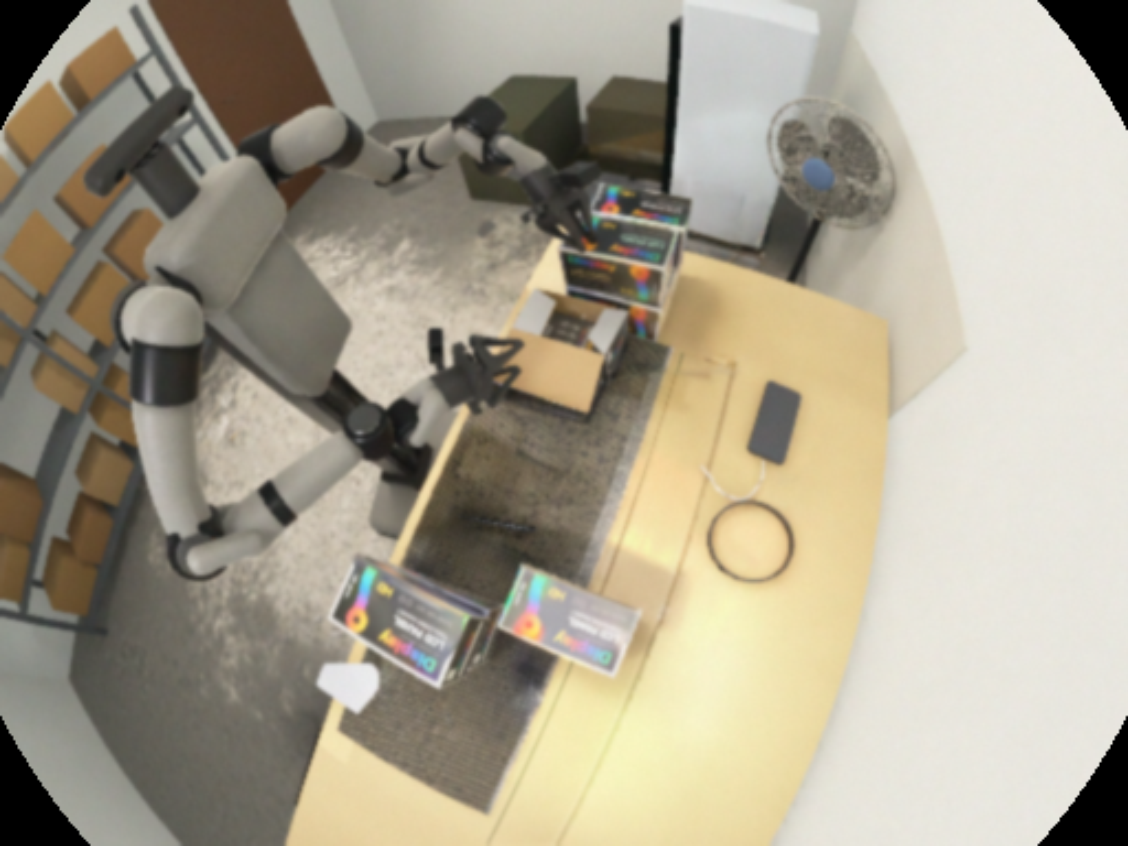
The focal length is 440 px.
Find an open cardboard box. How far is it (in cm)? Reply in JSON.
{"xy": [549, 358], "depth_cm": 73.4}
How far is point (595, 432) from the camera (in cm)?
77.0
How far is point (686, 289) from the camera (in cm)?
88.4
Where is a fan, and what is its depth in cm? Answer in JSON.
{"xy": [809, 161], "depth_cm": 92.1}
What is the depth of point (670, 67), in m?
1.158
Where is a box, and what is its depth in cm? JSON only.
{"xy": [437, 640], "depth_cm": 46.5}
